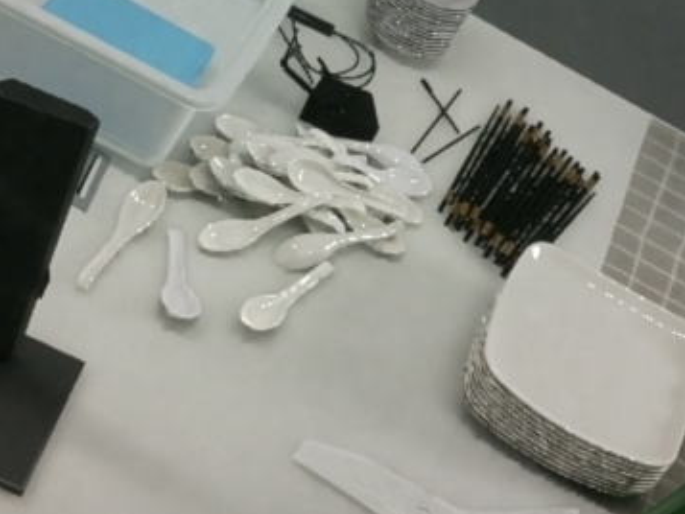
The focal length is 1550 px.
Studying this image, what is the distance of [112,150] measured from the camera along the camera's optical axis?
5.604 feet

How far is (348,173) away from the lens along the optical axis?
1777mm

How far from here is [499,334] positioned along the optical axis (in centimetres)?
163.9

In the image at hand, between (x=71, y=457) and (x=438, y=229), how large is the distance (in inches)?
22.33

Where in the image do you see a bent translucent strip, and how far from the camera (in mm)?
[401,505], 1527 mm

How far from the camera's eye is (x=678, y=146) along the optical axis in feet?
6.853

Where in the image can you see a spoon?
[271, 305]

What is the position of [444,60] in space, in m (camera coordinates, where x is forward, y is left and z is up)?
(2.026, -0.133, 0.257)

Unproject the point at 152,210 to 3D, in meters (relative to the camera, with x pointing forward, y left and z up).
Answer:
(1.658, 0.203, 0.050)

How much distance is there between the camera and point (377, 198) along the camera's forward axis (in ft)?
5.779

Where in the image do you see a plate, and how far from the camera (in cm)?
[580, 359], 166.4 cm

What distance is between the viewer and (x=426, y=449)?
1598 mm

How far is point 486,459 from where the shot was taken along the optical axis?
1619mm

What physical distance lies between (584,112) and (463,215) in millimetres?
331

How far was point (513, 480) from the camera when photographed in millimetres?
1614
